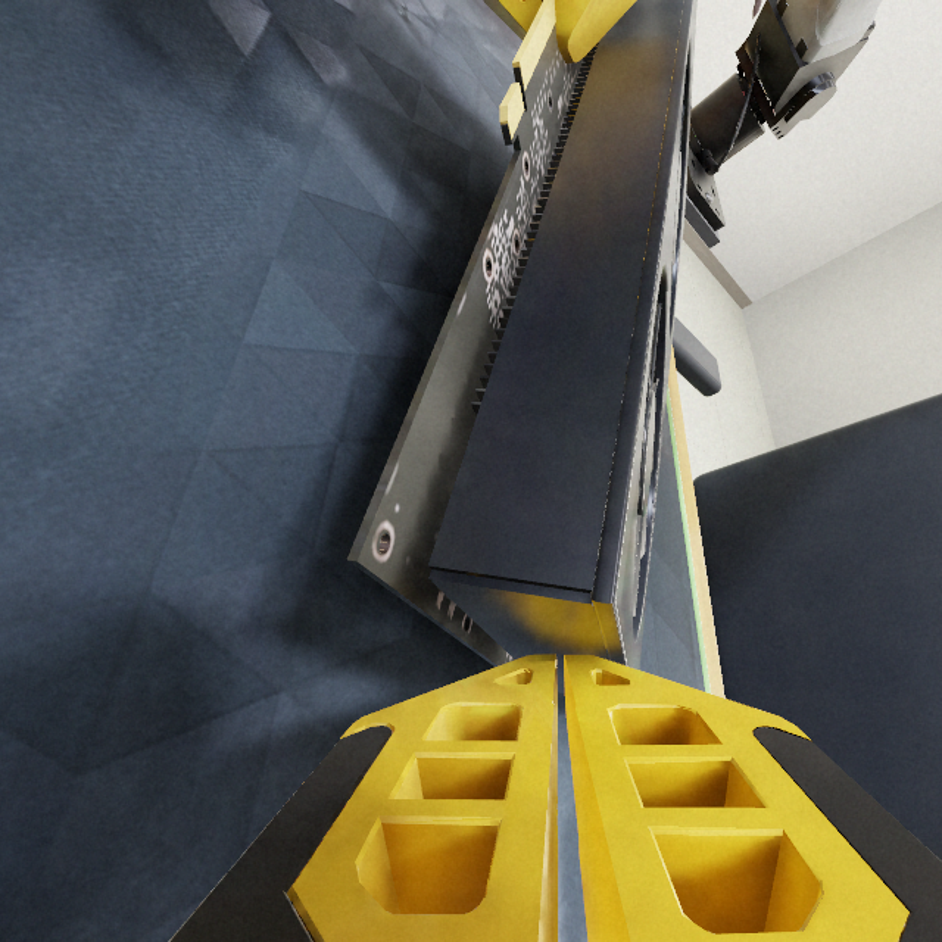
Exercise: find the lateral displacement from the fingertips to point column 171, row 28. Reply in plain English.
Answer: 104 mm to the left, more or less.
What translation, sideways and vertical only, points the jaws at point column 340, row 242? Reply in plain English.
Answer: Approximately 64 mm to the left and 76 mm up.
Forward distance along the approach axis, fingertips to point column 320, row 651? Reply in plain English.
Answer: 16 mm or so.
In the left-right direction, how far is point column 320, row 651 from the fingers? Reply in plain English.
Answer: Something like 51 mm to the left.
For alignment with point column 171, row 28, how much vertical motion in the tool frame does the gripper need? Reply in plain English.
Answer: Around 128 mm up, I think.
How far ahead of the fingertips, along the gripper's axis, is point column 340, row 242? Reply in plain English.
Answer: Still 95 mm.
